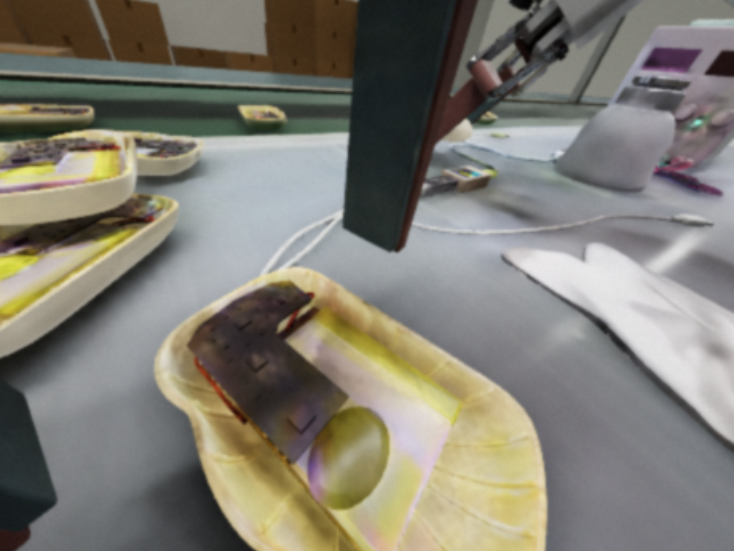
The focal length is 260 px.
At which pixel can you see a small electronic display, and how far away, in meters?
(471, 182), 0.224 meters

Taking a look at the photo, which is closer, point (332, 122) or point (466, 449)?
point (466, 449)

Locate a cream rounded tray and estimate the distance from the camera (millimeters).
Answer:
(323,372), 73 millimeters

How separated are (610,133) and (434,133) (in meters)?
0.329

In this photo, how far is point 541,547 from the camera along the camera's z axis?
0.165 ft

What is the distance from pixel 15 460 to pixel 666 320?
204mm

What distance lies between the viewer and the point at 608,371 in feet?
0.344

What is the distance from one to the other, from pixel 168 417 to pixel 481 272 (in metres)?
0.144

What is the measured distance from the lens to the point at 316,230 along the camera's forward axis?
15.5 centimetres

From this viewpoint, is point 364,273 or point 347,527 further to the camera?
point 364,273

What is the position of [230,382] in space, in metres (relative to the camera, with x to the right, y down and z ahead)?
(-0.035, 0.027, 0.065)

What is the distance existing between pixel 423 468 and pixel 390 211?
6.1 cm

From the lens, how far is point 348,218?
0.263ft

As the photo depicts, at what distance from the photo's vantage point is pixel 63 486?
0.058m

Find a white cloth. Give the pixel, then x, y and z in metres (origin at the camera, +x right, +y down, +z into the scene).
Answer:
[730, 379], at (0.135, 0.038, 0.105)

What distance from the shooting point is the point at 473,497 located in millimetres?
64

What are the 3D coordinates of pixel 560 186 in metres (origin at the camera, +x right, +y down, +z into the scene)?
(0.199, -0.093, 0.275)

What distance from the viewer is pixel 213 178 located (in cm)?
19.4

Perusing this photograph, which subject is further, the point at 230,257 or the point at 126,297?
the point at 230,257

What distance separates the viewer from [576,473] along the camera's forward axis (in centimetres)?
7.7
